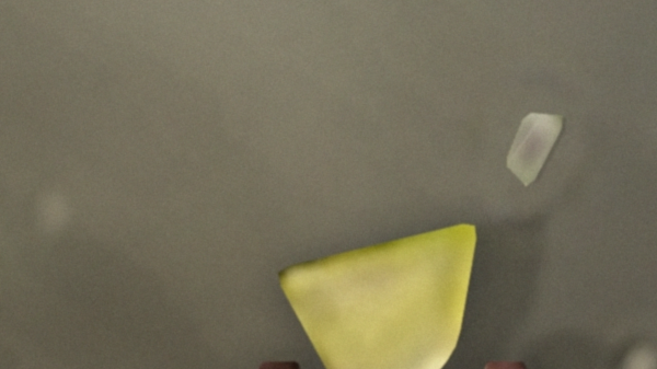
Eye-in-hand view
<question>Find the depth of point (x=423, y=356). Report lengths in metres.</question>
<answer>Roughly 0.121 metres from the viewpoint.</answer>
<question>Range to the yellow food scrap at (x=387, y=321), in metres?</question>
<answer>0.119 metres from the camera.</answer>
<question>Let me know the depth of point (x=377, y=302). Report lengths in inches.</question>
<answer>4.7 inches.</answer>
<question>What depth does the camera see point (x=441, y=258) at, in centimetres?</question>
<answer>Maybe 11.9 centimetres.</answer>
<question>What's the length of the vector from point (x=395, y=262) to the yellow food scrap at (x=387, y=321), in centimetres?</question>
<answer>Roughly 0.6 centimetres.</answer>
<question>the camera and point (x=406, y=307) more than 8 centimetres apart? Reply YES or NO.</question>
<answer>YES</answer>
